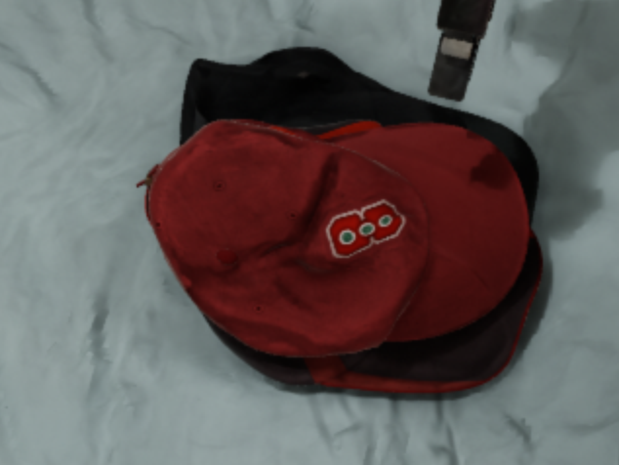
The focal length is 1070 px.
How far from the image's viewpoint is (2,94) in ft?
3.083

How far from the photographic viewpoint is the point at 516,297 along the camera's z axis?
0.765 meters

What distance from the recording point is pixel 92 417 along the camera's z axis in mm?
785

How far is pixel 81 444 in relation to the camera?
78.6 cm

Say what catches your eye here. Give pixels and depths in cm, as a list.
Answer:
- red cap [282, 276]: 73.2 cm

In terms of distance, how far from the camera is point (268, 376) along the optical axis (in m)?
0.766

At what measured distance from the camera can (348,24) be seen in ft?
3.104

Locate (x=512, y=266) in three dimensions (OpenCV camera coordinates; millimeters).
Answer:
(136, 23, 739)

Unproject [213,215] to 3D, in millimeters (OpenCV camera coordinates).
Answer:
(-64, -11, 717)

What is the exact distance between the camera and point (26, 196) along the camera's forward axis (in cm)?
87.0

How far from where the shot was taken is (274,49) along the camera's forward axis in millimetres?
932
